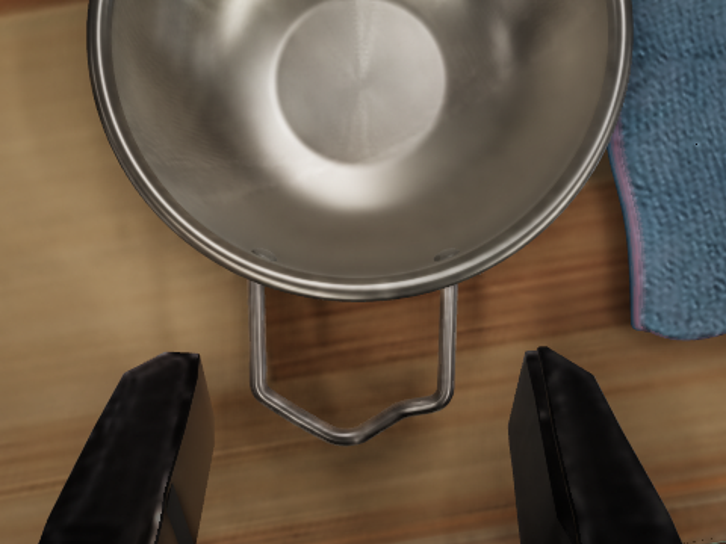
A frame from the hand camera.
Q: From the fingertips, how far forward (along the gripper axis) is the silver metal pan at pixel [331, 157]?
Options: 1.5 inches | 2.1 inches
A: 2.1 inches
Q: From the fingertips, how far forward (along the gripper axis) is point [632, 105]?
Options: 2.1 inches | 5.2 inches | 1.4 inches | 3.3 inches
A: 2.1 inches
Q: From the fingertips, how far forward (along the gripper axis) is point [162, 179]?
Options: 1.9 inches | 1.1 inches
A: 1.1 inches
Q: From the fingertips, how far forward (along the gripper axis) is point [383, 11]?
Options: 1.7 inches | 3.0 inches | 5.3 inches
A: 3.0 inches
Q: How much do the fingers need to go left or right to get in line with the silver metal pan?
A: Left 0.2 inches.
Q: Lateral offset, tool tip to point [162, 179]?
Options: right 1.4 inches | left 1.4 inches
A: left 1.4 inches
